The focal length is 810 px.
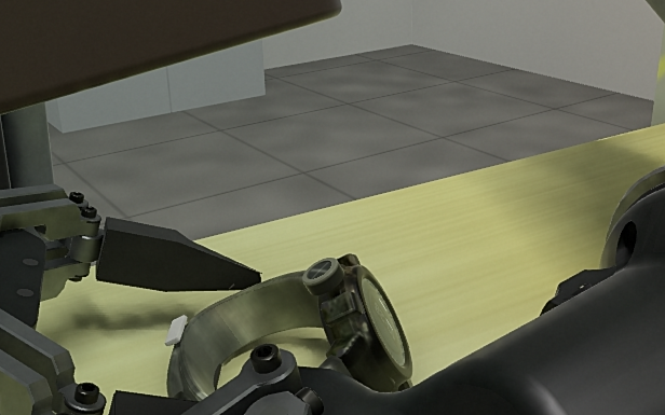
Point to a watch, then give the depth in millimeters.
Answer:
(358, 348), 235 millimeters

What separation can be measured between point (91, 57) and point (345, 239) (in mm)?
297

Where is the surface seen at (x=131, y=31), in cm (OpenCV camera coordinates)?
(-2.2, -1.9, 8.7)

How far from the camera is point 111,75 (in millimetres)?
85

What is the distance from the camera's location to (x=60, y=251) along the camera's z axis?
0.297 metres

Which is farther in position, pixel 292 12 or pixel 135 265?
pixel 135 265

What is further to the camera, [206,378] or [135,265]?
[135,265]

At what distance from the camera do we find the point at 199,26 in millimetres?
95

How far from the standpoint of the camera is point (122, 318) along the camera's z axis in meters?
0.315

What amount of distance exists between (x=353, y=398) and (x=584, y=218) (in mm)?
278

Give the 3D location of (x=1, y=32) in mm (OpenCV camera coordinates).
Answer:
(-31, -16, 75)

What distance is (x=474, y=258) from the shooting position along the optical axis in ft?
1.163

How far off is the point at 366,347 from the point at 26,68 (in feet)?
0.574

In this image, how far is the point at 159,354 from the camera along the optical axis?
0.954ft

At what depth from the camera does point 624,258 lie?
0.154 meters

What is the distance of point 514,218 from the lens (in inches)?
15.48

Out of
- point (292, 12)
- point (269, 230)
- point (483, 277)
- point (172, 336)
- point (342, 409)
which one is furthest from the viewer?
point (269, 230)

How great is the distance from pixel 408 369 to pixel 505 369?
5.42 inches
